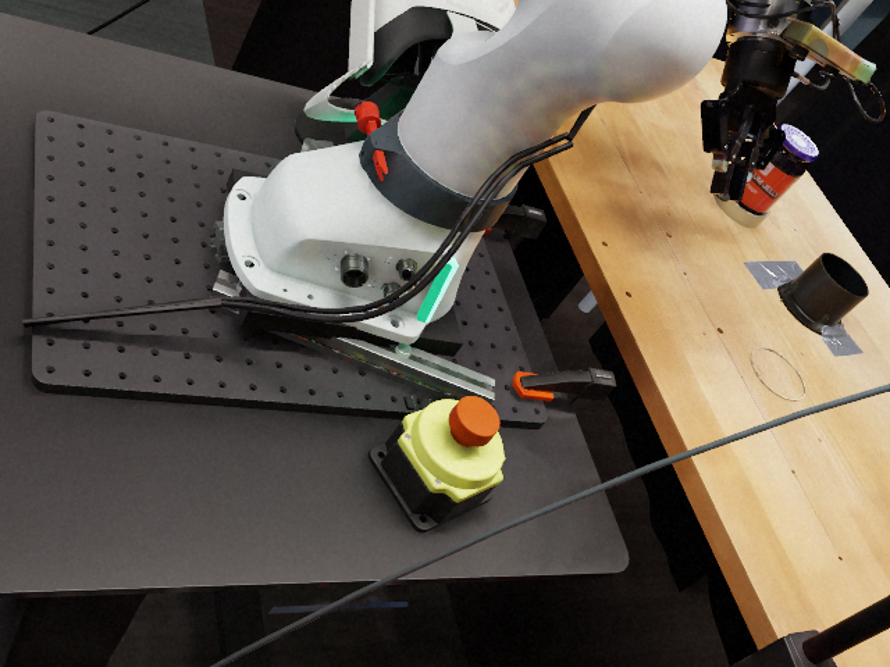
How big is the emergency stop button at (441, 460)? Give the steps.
Actual size: about 10.1 cm
Edges: (388, 487), (499, 433)
Apparent size = sqrt((499 - 388)^2 + (487 - 433)^2) = 123 px
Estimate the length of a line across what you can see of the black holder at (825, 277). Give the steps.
Actual size: about 7.8 cm
Edges: (806, 269), (842, 317)
Apparent size = sqrt((842 - 806)^2 + (317 - 269)^2) = 60 px
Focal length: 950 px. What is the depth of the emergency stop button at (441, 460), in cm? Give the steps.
Depth = focal length * actual size / apparent size = 950 * 10.1 / 123 = 78.0 cm
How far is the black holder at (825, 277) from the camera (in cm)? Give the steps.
Depth = focal length * actual size / apparent size = 950 * 7.8 / 60 = 123.5 cm
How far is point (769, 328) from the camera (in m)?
1.196
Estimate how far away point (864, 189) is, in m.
1.798
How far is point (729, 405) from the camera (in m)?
1.049
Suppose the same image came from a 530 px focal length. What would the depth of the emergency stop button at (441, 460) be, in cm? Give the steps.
Depth = focal length * actual size / apparent size = 530 * 10.1 / 123 = 43.5 cm
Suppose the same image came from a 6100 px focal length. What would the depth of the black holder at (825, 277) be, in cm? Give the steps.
Depth = focal length * actual size / apparent size = 6100 * 7.8 / 60 = 793.0 cm
